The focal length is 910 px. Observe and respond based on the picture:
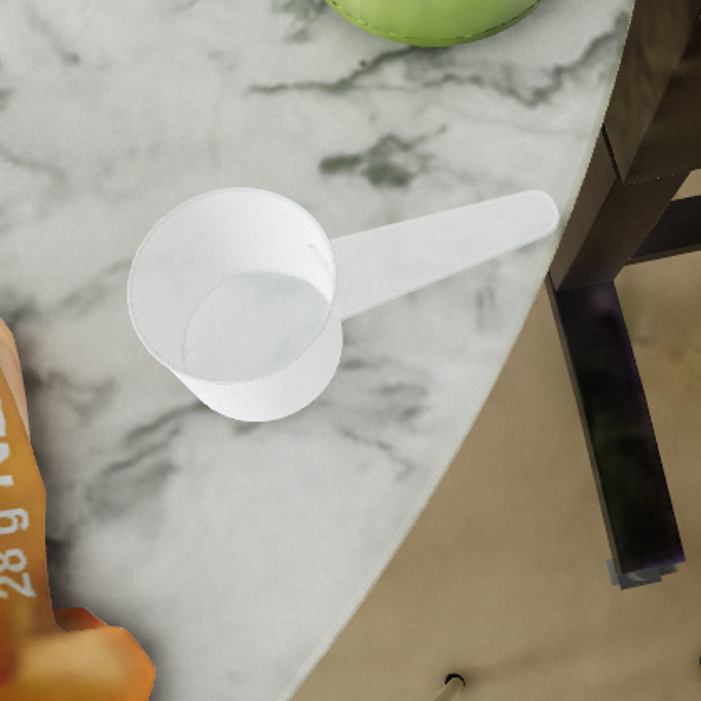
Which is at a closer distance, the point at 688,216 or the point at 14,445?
the point at 14,445

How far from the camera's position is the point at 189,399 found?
247mm

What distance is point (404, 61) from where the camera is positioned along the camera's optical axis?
0.893 feet

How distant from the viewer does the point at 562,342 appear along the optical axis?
2.806ft

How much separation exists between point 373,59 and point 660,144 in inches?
12.77

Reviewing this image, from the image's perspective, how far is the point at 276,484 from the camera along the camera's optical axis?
9.42 inches

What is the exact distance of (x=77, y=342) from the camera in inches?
9.95

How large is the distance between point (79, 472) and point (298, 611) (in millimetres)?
70

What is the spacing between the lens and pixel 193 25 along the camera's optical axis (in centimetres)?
27.9

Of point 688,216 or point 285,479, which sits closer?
point 285,479

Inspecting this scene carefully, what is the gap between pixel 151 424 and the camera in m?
0.24

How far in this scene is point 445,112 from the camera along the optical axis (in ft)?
0.88

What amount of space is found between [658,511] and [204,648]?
651mm

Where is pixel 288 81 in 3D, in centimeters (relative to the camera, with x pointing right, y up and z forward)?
(-1.8, 7.9, 27.2)

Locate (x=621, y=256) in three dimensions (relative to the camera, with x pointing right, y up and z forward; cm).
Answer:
(23.1, 7.9, 78.0)

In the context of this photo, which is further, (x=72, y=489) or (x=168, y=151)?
(x=168, y=151)

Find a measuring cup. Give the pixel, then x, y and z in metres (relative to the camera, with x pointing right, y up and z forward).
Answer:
(266, 315), at (-0.023, 0.010, 0.251)

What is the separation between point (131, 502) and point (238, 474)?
2.9 centimetres
